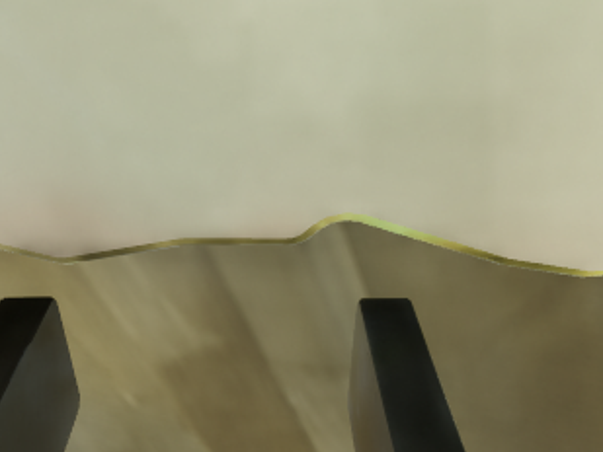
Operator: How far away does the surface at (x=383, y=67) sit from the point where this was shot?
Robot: Roughly 2.4 in
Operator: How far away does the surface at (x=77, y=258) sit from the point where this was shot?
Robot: Roughly 2.8 in
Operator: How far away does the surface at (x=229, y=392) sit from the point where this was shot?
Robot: Roughly 5.5 in
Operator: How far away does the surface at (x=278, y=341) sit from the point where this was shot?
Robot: Roughly 5.2 in
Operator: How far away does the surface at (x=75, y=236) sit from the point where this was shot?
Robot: Roughly 2.7 in
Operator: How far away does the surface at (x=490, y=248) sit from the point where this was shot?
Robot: Roughly 2.9 in
